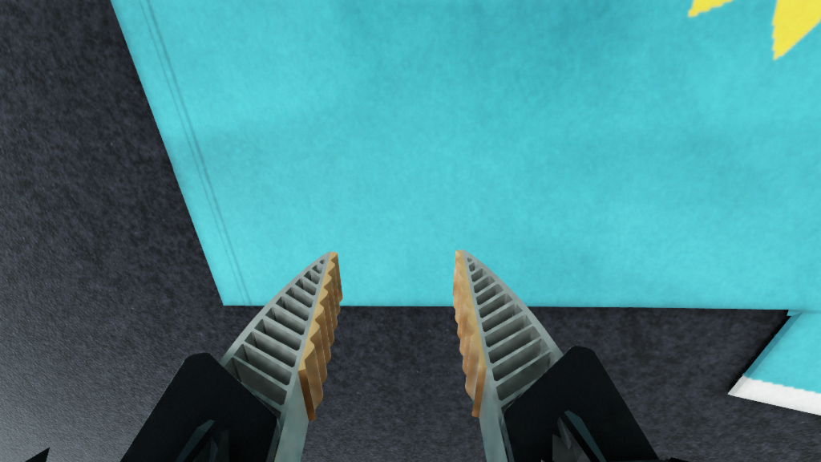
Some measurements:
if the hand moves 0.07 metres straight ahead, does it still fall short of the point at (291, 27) yes
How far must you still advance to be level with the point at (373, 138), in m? About 0.082 metres.
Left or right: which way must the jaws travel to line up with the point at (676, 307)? My answer: right.
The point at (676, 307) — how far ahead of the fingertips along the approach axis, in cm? Estimated 4.5 centimetres.
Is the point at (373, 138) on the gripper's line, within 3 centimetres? yes
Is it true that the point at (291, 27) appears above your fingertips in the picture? Yes.
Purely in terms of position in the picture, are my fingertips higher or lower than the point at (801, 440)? The fingertips are higher in the picture.
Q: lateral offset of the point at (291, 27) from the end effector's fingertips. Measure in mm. 41 millimetres to the left or so.
